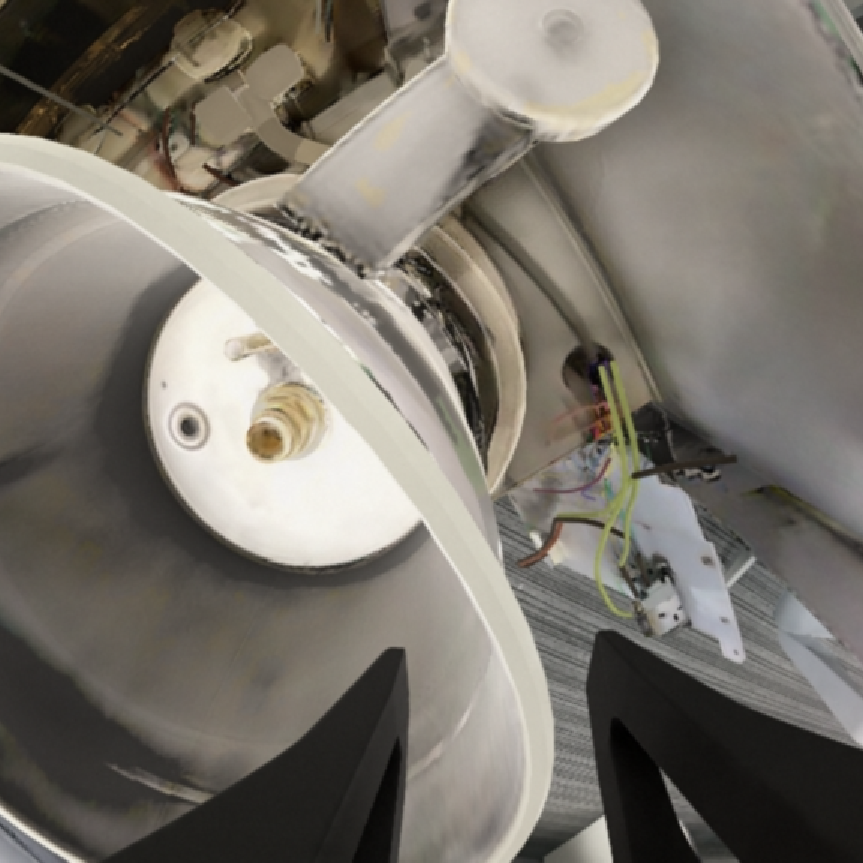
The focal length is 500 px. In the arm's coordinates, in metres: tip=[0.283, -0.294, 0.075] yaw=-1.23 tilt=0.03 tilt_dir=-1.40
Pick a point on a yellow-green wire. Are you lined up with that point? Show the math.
Yellow-green wire: at (624, 484)
Going straight down, the gripper lands at: (497, 653)
Offset right in the image ≈ 0.077 m
Offset up in the image ≈ -0.029 m (measured parallel to the ground, though from here the point appears above the landing spot)
Image right, in the arm's axes = (cos(yaw), sin(yaw)) = (cos(-1.23), sin(-1.23)) = (0.334, -0.942)
Image up, in the arm's axes = (-sin(yaw), cos(yaw)) = (0.942, 0.334)
Move = offset right × image right + offset up × image up = 0.077 × (0.334, -0.942) + (-0.029) × (0.942, 0.334) = (-0.002, -0.082) m
New position = tip + move = (0.283, -0.294) + (-0.002, -0.082) = (0.281, -0.376) m
Distance to move = √((-0.002)² + (-0.082)²) = 0.082 m
Lined up (within 0.02 m)? 0.082 ≥ 0.02, so no
